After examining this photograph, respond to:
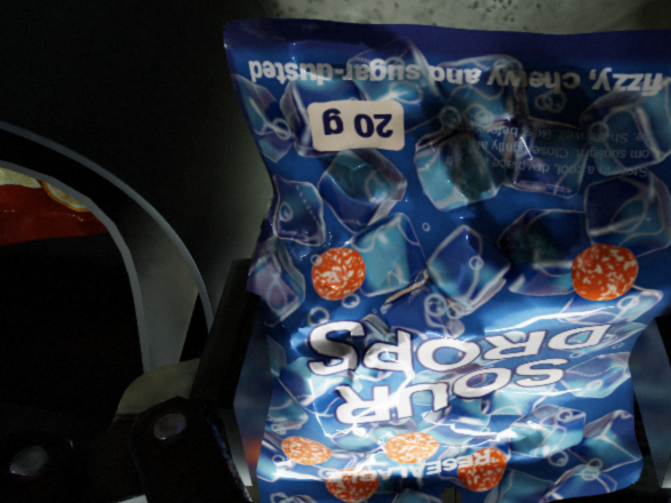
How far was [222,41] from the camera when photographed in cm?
32.1

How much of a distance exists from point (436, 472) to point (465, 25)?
0.243m

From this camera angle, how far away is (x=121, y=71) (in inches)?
10.87

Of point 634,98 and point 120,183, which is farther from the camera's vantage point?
point 120,183

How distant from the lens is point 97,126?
0.259m

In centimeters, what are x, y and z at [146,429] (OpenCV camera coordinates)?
(-2.7, 2.5, 12.1)

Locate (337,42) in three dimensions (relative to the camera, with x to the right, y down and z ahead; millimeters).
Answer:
(0, -32, 124)

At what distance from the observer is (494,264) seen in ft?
0.415

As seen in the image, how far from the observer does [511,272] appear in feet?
0.415

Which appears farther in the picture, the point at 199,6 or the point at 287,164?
the point at 199,6

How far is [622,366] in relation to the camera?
0.155 m

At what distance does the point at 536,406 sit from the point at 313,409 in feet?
0.148

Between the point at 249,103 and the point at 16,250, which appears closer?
the point at 249,103

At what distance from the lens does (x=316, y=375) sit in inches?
5.82

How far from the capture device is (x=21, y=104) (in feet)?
0.820

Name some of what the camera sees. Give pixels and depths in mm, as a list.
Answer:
- blue sachet (524,222): 125 mm

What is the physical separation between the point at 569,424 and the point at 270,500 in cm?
6.6

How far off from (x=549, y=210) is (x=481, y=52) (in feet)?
0.088
